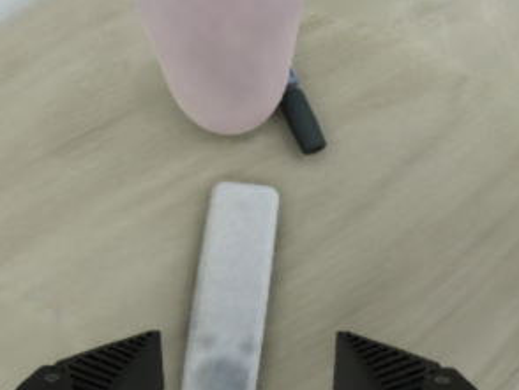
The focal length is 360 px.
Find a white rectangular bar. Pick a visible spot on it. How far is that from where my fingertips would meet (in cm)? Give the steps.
Where the fingertips would meet: pixel (248, 357), depth ≈ 13.5 cm
White rectangular bar: pixel (221, 265), depth ≈ 18.5 cm
Ahead = object depth - fingertip depth = 18.5 - 13.5 = 5.0 cm
Right of the fingertips ≈ -1.5 cm
Down from the fingertips ≈ -2.8 cm
Total distance = √(ahead² + right² + down²) = √(5.0² + (-1.5)² + (-2.8)²) = 5.9 cm
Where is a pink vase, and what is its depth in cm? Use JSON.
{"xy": [212, 2], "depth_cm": 10.7}
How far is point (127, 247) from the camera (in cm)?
20.2
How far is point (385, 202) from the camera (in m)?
0.212
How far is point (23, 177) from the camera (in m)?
0.217
